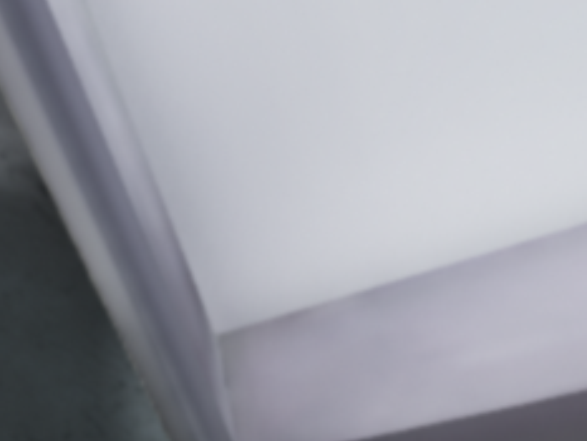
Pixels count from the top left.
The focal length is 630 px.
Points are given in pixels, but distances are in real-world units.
Between the spot at (331,137) and the spot at (414,172), how far is it? Tell me briefly.
=> Approximately 1.3 cm.
Between the spot at (96,396) and the spot at (474,64), how far is it? Tell me briefly.
=> Approximately 7.3 cm.
Between the spot at (258,386) and the spot at (492,336), how far is it? Tell me briefly.
=> Approximately 2.9 cm.
What's the z-distance of the spot at (414,172) from the camera? Answer in a sentence.
=> It's about 9.2 cm away.
Check whether the distance from the camera to the spot at (474,64) is below 4 cm.
=> No
I'm checking: the spot at (96,396) further than 17 cm from the camera?
=> No
Give the depth of the spot at (331,137) relative to the camera. Tell me briefly.
=> 8.6 cm from the camera.
